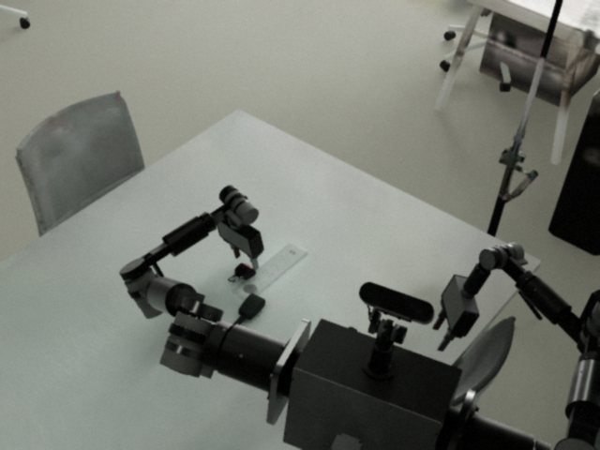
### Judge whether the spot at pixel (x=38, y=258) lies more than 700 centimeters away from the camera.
No.

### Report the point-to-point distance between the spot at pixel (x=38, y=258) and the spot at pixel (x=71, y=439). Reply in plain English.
Measured point to point, the spot at pixel (x=38, y=258) and the spot at pixel (x=71, y=439) are 68 centimeters apart.

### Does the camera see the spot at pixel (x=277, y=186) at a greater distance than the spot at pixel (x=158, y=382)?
Yes.

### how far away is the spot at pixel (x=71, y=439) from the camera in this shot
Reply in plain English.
Looking through the camera, the spot at pixel (x=71, y=439) is about 256 centimeters away.

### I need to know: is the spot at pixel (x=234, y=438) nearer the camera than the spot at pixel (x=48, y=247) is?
Yes.

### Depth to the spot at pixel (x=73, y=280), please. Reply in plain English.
The distance between the lens and the spot at pixel (x=73, y=280) is 299 centimeters.

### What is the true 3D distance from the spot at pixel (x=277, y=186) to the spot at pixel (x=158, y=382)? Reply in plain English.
The spot at pixel (x=158, y=382) lies at a distance from the spot at pixel (x=277, y=186) of about 93 centimeters.

